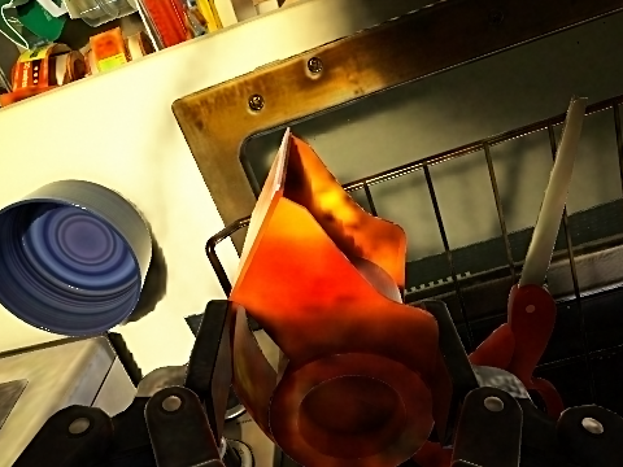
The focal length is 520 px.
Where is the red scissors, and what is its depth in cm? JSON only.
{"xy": [530, 327], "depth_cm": 24.4}
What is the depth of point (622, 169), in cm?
22.0
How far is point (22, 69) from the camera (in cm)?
46.4
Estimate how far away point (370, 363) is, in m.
0.14
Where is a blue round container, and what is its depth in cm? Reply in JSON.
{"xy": [72, 287], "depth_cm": 40.6}
